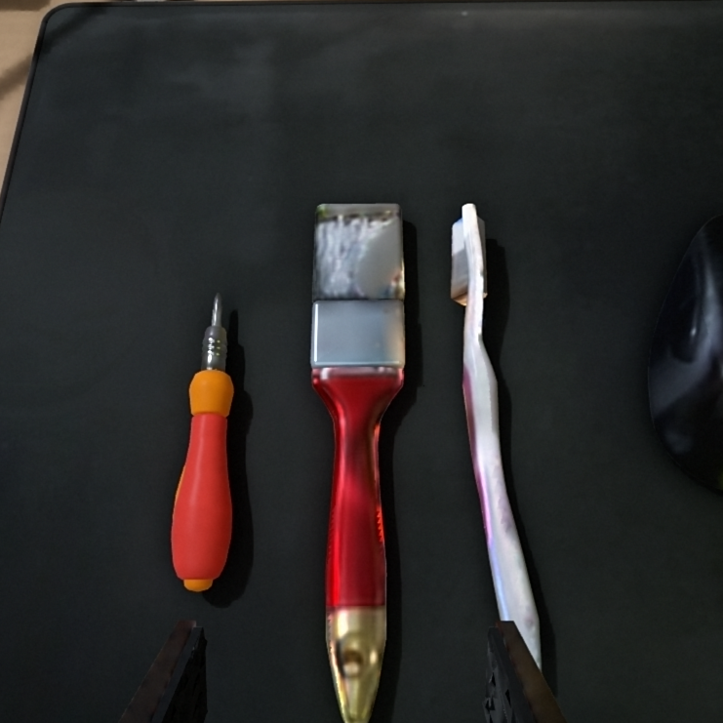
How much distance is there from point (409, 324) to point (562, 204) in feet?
0.298

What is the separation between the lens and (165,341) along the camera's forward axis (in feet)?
0.821

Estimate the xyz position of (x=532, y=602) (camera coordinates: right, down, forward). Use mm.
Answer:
(58, 83, 207)

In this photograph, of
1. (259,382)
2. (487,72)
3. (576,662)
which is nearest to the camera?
(576,662)

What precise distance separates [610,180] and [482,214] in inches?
2.42

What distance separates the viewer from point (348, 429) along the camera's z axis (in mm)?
226

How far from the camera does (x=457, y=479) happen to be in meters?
0.232

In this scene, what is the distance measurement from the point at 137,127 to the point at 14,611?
213mm

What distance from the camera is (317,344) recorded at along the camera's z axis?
0.236 meters

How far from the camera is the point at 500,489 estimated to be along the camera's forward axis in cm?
22.1

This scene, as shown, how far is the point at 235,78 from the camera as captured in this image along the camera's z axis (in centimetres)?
29.4

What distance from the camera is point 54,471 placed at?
233 millimetres

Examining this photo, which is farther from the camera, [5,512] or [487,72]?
[487,72]

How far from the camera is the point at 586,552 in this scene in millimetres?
223

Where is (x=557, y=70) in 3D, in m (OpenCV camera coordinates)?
(0.096, -0.142, 0.295)

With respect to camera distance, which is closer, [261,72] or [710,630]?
[710,630]

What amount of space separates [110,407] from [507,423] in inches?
6.24
